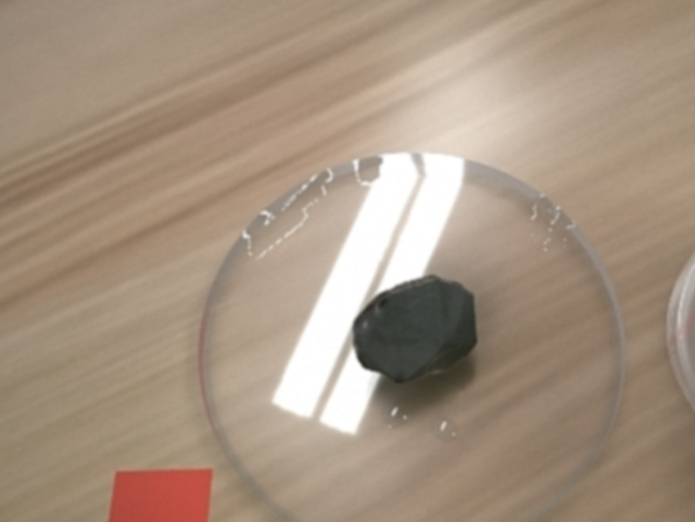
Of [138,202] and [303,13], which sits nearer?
[138,202]

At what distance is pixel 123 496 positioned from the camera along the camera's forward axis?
0.16 m

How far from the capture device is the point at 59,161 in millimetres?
197

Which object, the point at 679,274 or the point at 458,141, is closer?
the point at 679,274

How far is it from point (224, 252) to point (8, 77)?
0.08 meters

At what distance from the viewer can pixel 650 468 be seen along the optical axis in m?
0.15

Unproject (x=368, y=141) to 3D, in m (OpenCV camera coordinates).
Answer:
(0.006, -0.030, 0.192)

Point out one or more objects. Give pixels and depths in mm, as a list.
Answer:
- clear petri dish (517, 439): 155 mm
- grey mineral (404, 342): 153 mm

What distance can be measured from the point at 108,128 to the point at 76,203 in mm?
22

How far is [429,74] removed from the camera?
19.9 centimetres

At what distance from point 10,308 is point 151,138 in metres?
0.05

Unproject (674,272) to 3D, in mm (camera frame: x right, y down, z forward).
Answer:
(75, 3, 169)

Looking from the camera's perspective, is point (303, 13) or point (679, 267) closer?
point (679, 267)

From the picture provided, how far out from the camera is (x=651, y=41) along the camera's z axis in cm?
19.8

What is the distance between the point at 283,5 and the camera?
0.699 feet

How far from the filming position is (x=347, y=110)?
0.645ft

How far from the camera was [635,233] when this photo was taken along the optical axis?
175mm

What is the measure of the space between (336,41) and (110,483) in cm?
12.3
